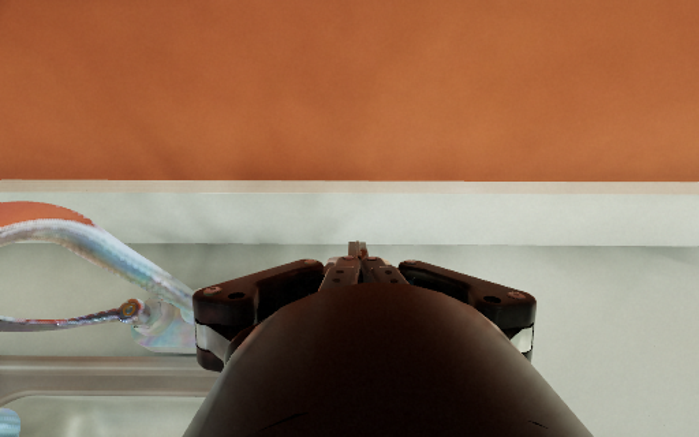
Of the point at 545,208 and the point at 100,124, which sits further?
the point at 545,208

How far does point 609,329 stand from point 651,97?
23.0 cm

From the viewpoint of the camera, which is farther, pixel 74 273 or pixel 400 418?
pixel 74 273

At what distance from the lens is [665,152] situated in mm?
249

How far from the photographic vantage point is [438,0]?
0.157m

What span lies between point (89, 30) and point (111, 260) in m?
0.128

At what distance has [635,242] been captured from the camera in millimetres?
352

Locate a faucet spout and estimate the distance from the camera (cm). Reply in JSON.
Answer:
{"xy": [44, 219], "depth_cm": 12.8}

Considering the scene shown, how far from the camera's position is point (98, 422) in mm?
362

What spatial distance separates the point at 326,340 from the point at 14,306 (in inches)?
18.08

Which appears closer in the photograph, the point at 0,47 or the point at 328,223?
the point at 0,47

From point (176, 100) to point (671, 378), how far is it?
487mm

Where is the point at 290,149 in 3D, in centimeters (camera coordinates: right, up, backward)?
(-4.8, 5.6, -24.9)

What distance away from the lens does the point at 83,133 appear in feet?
0.774

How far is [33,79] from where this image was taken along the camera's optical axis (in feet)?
0.647

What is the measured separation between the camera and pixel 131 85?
200mm

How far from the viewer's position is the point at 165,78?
0.642 feet

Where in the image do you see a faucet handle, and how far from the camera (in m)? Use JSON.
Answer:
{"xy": [134, 312], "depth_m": 0.258}

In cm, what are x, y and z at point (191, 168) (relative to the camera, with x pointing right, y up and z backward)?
(-13.9, 4.4, -27.1)
